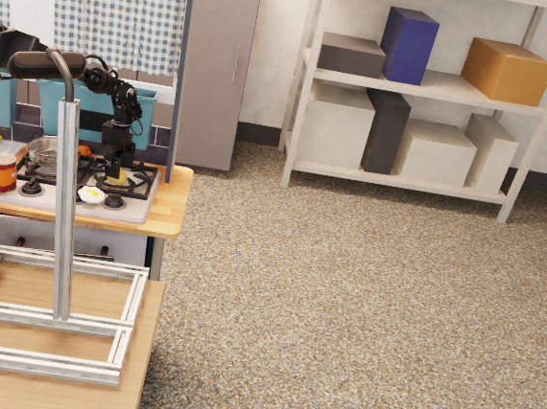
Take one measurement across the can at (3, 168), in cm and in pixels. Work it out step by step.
Real span: about 7.4 cm
Edges: (3, 153), (4, 192)
Span in pixels = sqrt((4 - 3)^2 + (192 - 153)^2) = 39 px
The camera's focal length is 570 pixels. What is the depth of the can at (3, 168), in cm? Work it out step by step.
Depth = focal length * real span / span in pixels = 570 * 7.4 / 39 = 108.2 cm
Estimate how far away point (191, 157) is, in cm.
242.4
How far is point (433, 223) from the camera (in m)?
2.434
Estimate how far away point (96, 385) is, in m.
0.722
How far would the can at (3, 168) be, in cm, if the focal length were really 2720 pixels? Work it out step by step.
Depth = focal length * real span / span in pixels = 2720 * 7.4 / 39 = 516.1 cm
